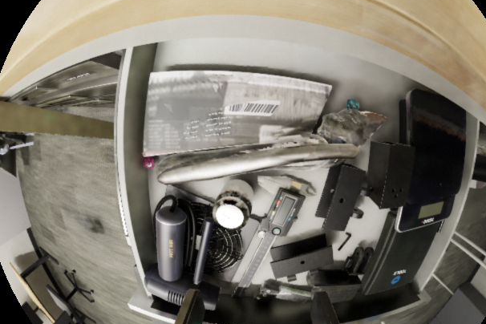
> Side offset from my fingertips to the black bracket near (348, 185), in mm? Answer in JSON. Positive means right.
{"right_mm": 99}
> Side of the weight near (237, 212) with respect to the end effector: left or right? Answer in JSON.
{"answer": "left"}
> Does the robot need to move its hand up or down, as its camera sees things, to point at the black bracket near (348, 185)? Answer in JSON.
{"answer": "up"}
> Determine the axial distance between the fingertips and point (394, 257). Report lengths in mm. Answer in JSON.
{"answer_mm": 110}
> In gripper coordinates, how is the bagged pack near (174, 116) offset from the fingertips, in mm? Answer in JSON. Use signs: + is right and down and forward.
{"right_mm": -87, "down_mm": -106, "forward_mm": 117}
> Give me the fingertip distance to the hot air gun near (168, 286). Report lengths in mm. Answer in JSON.
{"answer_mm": 186}
> In the camera's picture, would you move the gripper up or down to point at point (283, 309)? Answer in JSON.
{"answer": "down"}
> Left or right: where is point (394, 257) relative to the jaws? Answer in JSON.
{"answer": "right"}
